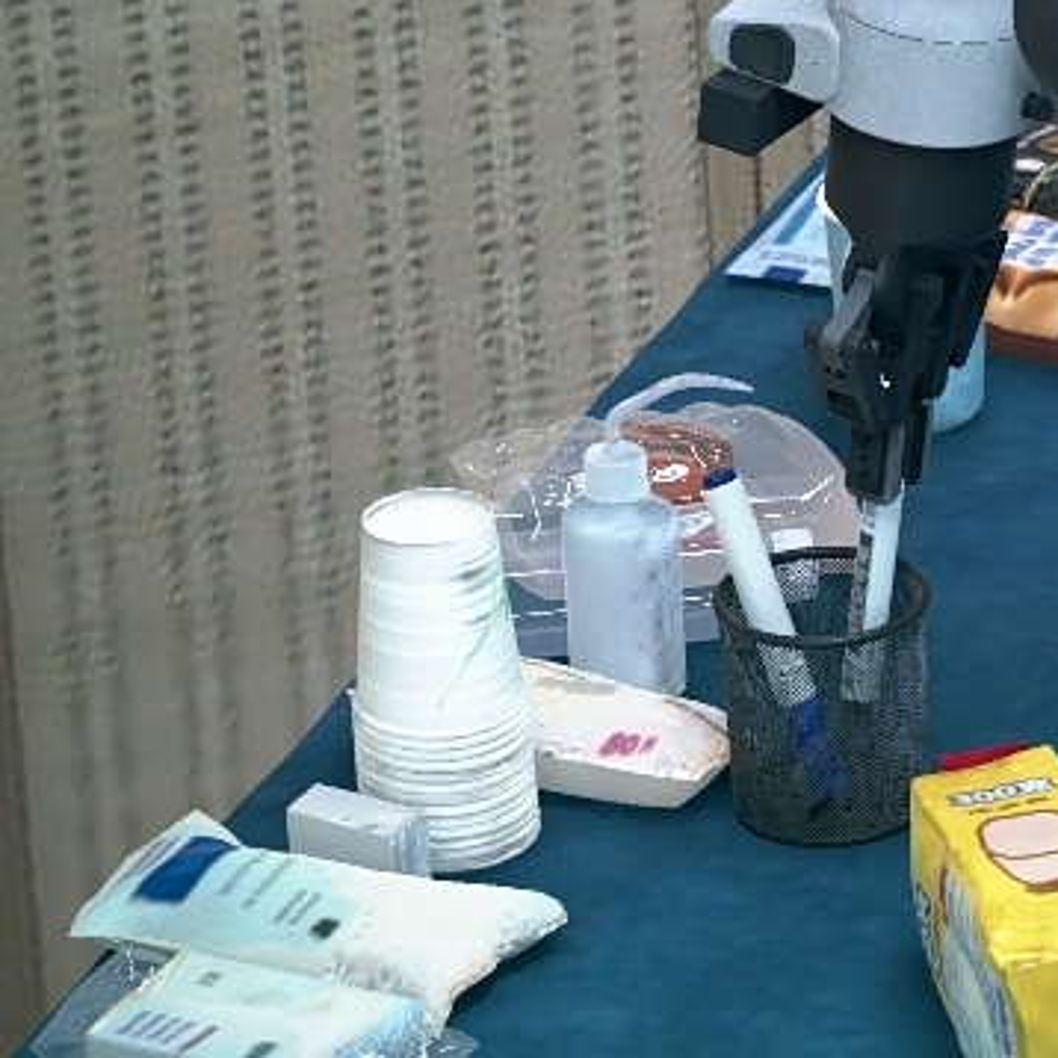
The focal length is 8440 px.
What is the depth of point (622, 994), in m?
3.357
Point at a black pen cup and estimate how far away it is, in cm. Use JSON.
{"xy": [840, 817], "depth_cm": 345.8}
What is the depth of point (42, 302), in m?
4.553
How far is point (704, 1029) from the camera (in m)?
3.329
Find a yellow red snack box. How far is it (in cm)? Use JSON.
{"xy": [1029, 932], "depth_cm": 319.2}
